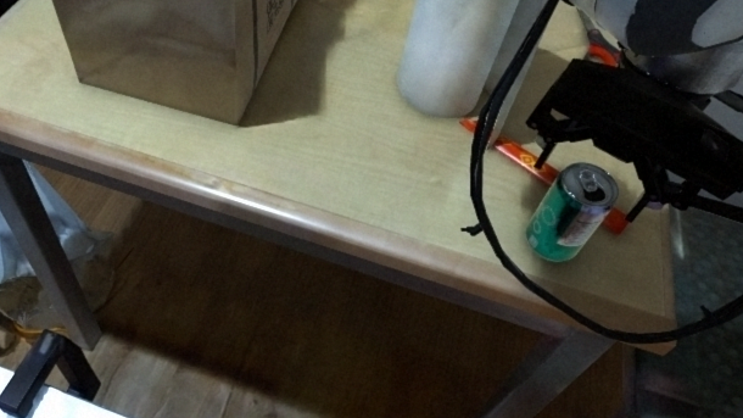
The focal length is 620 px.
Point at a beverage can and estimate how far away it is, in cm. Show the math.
Location: (584, 205)
Edge pixels: (536, 254), (602, 169)
Apparent size = √((602 − 536)² + (254 − 169)²) = 108 px
Actual size ≈ 11.1 cm
Depth = focal length × actual size / apparent size = 620 × 11.1 / 108 = 63.7 cm
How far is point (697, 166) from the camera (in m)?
0.410
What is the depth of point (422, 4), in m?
0.712
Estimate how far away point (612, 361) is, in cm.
140.1
